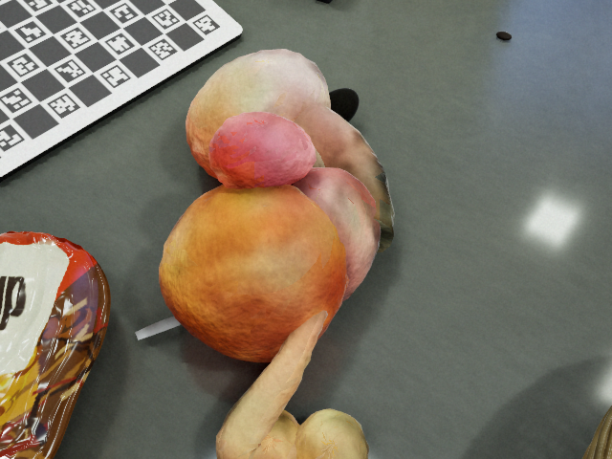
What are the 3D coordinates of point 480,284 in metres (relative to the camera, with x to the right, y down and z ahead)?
(0.088, 0.028, 0.333)

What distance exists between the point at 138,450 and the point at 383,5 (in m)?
0.374

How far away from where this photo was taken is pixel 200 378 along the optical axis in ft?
0.987

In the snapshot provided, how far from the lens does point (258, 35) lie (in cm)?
48.2

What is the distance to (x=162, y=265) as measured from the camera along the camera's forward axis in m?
0.283

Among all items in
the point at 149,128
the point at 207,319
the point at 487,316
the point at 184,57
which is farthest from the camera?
the point at 184,57

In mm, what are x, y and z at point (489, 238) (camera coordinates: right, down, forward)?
(98, 5, 352)

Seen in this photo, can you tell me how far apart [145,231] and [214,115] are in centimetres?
7.4

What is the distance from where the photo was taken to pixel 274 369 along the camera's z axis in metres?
0.264

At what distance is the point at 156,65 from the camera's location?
44.3cm

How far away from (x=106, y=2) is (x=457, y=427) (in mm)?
363

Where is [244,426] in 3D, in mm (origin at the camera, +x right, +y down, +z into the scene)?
(-24, 76, 256)

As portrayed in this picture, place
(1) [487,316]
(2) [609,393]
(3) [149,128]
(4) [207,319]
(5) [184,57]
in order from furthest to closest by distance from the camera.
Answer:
(5) [184,57] → (3) [149,128] → (1) [487,316] → (2) [609,393] → (4) [207,319]

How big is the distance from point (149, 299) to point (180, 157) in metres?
0.104

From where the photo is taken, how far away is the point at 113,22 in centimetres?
45.2

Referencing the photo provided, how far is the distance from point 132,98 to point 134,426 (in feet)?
0.734

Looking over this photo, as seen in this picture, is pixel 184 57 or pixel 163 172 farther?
pixel 184 57

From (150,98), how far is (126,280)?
0.150 m

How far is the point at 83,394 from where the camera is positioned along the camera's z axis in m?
0.296

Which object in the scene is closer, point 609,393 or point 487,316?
point 609,393

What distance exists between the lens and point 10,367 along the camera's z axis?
260 millimetres

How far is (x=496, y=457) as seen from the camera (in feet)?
0.901
